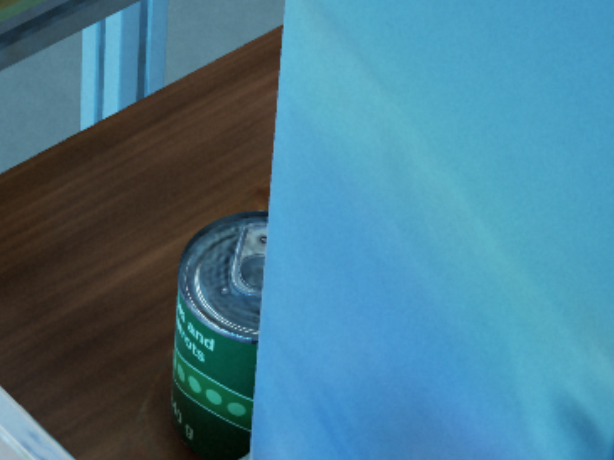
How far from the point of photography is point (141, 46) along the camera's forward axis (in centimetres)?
159.7

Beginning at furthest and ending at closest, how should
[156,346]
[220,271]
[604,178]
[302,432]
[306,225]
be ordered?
[156,346] → [220,271] → [302,432] → [306,225] → [604,178]

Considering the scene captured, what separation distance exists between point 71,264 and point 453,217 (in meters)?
0.344

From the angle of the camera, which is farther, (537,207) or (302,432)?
(302,432)

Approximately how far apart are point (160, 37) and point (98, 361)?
558mm

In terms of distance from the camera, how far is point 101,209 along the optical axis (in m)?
1.112

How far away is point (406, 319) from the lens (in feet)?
2.702

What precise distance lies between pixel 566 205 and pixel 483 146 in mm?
32

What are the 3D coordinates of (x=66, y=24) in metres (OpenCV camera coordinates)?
(-0.107, -0.092, 1.174)

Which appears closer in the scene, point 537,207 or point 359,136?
point 537,207

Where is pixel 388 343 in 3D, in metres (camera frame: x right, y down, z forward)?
(0.026, 0.036, 0.839)

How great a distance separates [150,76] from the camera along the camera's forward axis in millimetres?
1604

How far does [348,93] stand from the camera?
2.586ft

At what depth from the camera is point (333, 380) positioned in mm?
879

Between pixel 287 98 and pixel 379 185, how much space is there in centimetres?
4.3

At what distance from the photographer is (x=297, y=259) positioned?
85.9cm

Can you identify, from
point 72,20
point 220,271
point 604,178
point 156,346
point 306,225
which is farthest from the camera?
point 72,20

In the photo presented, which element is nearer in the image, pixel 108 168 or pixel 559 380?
pixel 559 380

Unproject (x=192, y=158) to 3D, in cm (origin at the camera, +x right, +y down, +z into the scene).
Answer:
(-5.0, -3.1, 113.7)

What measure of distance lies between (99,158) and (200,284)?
167 mm

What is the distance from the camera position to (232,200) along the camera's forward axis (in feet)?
3.680

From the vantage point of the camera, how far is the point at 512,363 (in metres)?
0.789

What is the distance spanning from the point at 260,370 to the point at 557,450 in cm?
15.4
